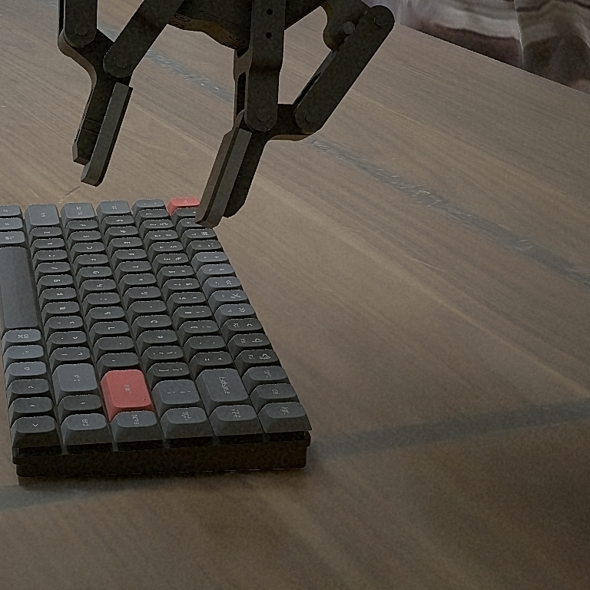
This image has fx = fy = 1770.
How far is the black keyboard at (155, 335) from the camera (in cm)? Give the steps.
Physical size ~ 11.4 cm
Edges: (0, 343), (264, 331)
Apparent size = sqrt((264 - 0)**2 + (343 - 331)**2) = 264 px
Depth = focal length * physical size / apparent size = 1770 * 11.4 / 264 = 76.4 cm
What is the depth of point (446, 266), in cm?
92.7
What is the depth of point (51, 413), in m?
0.680
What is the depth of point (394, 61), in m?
1.429
